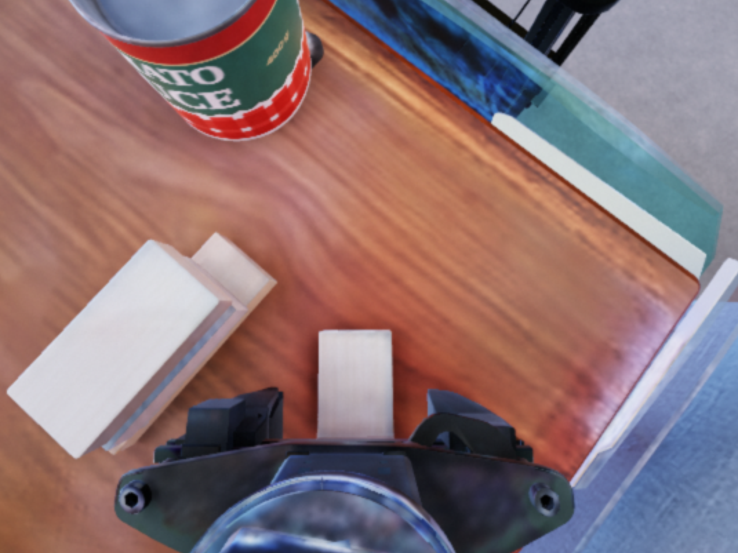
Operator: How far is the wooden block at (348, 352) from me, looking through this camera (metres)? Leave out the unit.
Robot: 0.180
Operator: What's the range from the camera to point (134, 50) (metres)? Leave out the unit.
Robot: 0.131
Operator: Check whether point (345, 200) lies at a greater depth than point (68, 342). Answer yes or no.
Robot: yes
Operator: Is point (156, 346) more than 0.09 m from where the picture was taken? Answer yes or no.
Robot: yes
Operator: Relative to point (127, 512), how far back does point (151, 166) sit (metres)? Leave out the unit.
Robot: 0.100
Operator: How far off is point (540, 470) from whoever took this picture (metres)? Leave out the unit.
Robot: 0.102
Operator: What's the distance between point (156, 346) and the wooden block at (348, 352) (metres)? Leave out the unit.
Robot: 0.072
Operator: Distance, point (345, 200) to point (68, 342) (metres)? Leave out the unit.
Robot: 0.115
